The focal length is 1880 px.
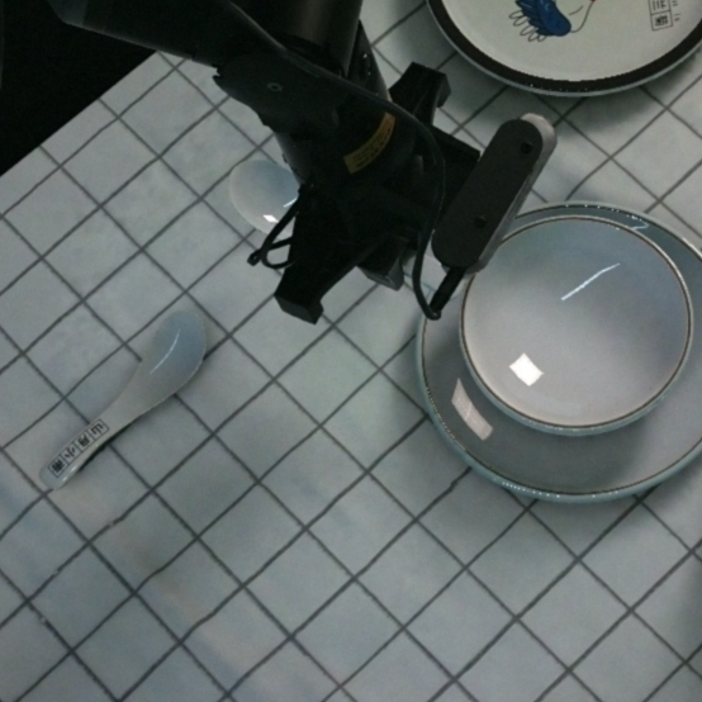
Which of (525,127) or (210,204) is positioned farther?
(210,204)

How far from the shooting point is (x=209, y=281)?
1103mm

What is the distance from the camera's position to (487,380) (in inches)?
40.22

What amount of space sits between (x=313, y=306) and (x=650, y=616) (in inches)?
10.22

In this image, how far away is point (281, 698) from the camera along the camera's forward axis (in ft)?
3.31

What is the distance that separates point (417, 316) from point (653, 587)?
0.20 metres

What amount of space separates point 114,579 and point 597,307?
1.015ft

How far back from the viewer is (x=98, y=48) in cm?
166.4

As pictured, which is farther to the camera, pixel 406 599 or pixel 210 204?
pixel 210 204

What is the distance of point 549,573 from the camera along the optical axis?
40.18 inches

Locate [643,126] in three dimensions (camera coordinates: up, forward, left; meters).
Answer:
(0.133, 1.114, -0.173)

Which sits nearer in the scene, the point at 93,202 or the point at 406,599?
the point at 406,599

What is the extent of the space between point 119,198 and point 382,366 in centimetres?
19.5

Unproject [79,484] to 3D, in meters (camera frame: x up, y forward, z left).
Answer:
(-0.076, 1.065, 0.154)

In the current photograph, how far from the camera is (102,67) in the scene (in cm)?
169.0

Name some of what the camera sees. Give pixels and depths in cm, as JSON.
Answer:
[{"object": "plain pale bowl", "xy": [613, 302], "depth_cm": 105.5}, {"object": "spoon", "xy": [172, 371], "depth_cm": 108.2}]

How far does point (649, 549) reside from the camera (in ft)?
3.35

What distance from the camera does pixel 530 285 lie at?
1.06 m
